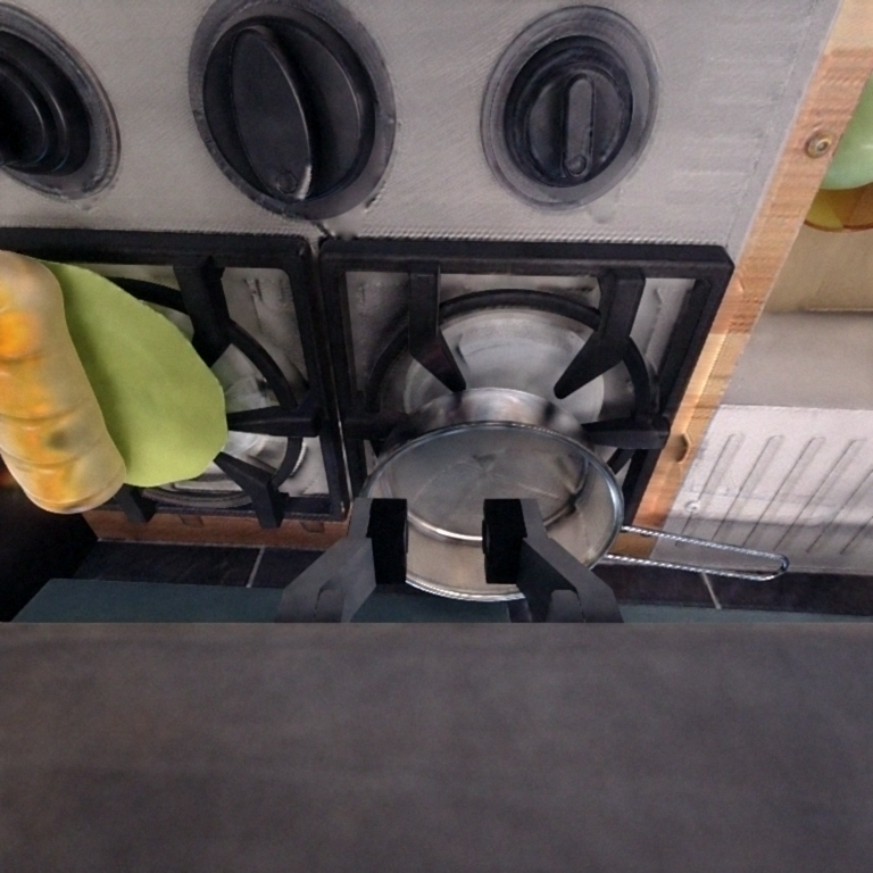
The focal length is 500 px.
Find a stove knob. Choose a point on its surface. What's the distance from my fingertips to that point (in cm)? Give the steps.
Where the fingertips would meet: at (445, 512), depth ≈ 14.6 cm
Stove knob: at (307, 121), depth ≈ 12.9 cm
Forward = object depth - fingertip depth = 12.9 - 14.6 = -1.7 cm
Right of the fingertips ≈ -3.6 cm
Down from the fingertips ≈ -10.3 cm
Straight-line distance = sqrt(forward^2 + right^2 + down^2) = sqrt((-1.7)^2 + (-3.6)^2 + (-10.3)^2) = 11.0 cm
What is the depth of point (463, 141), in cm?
14.9
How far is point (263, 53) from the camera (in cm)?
12.0
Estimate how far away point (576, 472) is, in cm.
20.6
